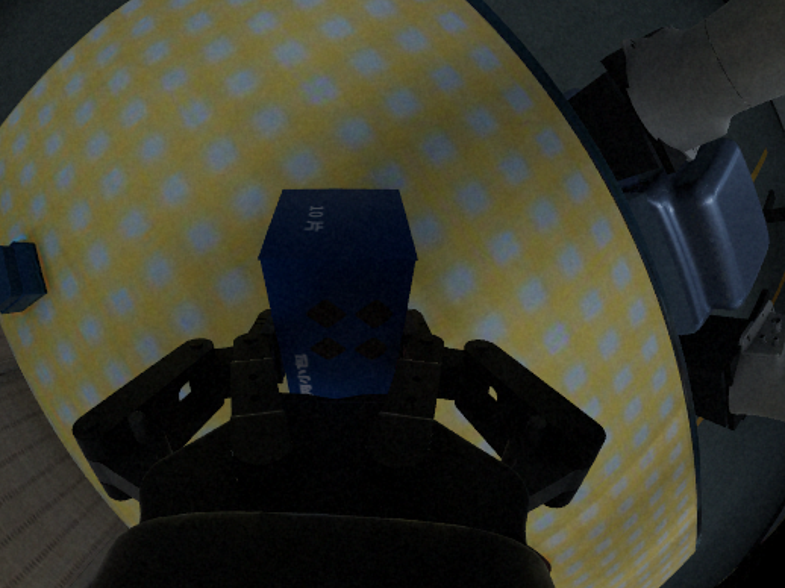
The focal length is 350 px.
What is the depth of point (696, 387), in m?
0.38
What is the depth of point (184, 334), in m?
0.30
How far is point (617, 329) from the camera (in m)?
0.31
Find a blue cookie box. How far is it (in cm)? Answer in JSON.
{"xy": [338, 352], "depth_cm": 12.5}
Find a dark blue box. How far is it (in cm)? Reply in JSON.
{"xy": [12, 281], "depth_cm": 24.9}
